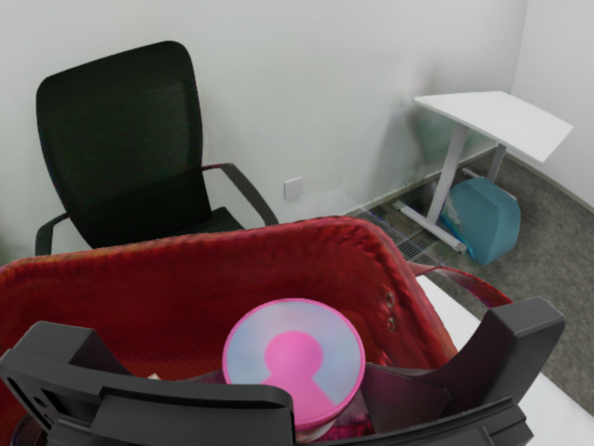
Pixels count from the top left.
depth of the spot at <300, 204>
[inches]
54.0 inches
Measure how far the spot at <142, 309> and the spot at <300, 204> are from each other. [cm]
117.4 centimetres
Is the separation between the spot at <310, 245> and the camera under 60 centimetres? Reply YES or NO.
YES
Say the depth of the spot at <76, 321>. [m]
0.211 metres
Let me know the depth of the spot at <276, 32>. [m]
0.836 metres
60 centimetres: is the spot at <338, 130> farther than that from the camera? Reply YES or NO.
YES
